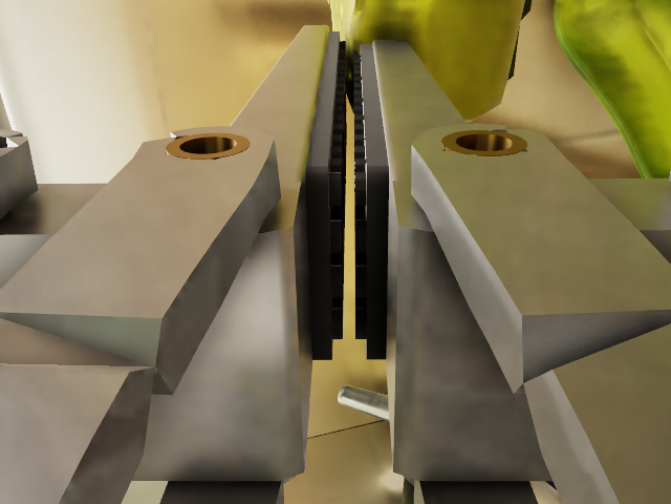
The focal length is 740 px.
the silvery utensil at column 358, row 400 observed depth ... 8.1 inches
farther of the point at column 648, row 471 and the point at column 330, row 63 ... The point at column 330, row 63
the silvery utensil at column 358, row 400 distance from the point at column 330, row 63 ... 4.9 inches
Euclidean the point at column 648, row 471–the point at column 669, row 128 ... 7.7 inches
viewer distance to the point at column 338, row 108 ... 3.5 inches
